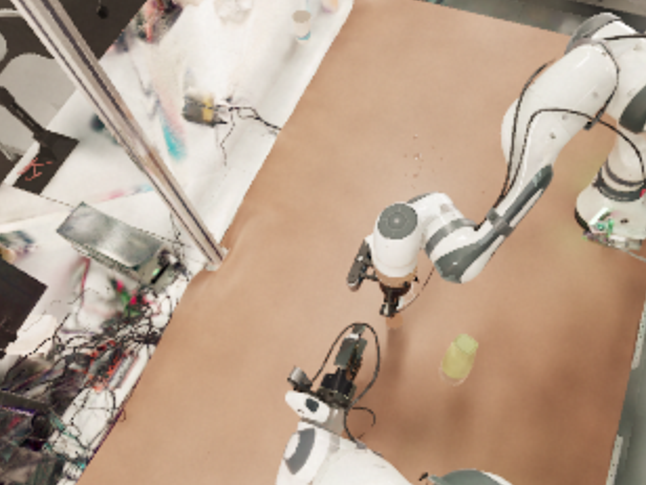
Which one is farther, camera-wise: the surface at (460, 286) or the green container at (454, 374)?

surface at (460, 286)

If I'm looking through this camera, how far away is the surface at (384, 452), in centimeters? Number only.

105

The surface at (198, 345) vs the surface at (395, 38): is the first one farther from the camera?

Nope

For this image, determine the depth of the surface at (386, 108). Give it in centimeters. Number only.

163

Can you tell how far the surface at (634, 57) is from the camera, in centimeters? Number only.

74

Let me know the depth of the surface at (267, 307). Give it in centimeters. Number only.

130

